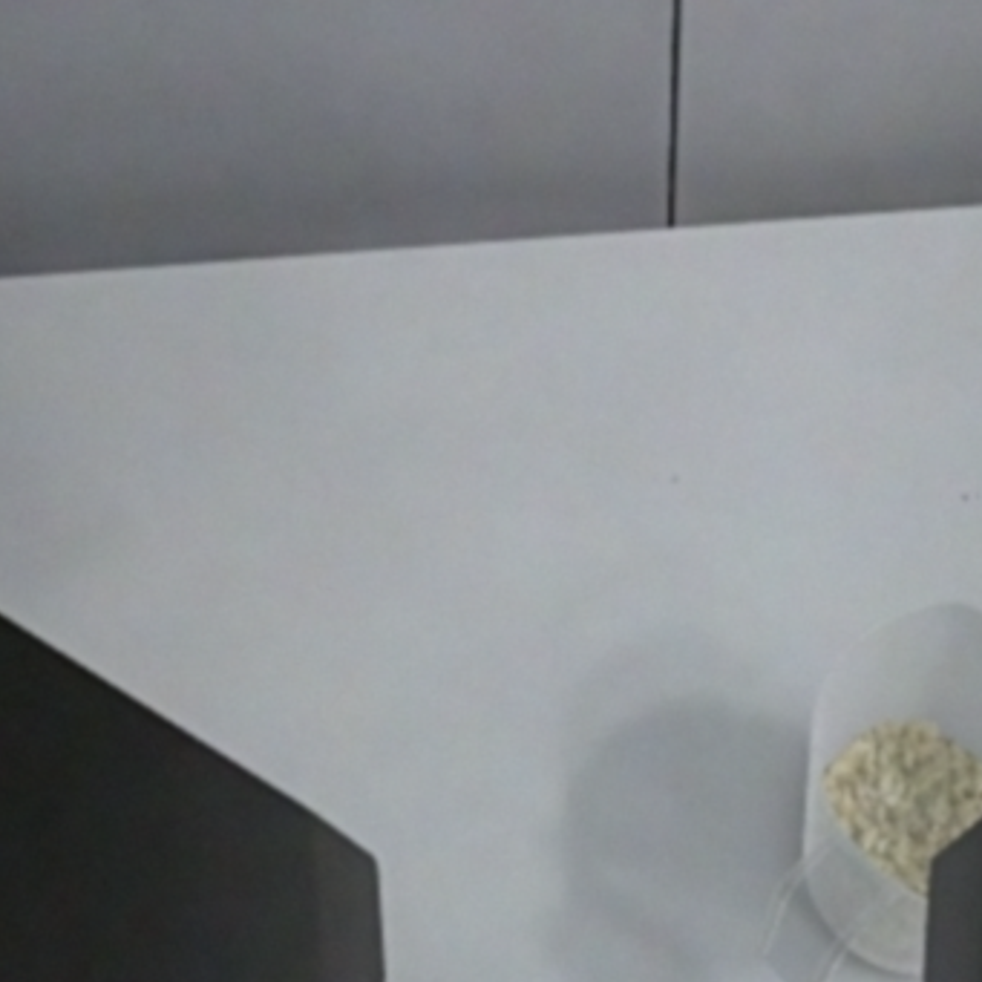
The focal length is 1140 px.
Operator: Relative to my gripper, is the spot at (113,413) on the left or the right?
Robot: left
Operator: Give me the range from the camera to the spot at (660,312). Measure in cm. Number only.
Robot: 42.1
Operator: Distance the end effector must still advance to come level with the spot at (113,413)? Measure in cm. Number only.
Robot: 30.4
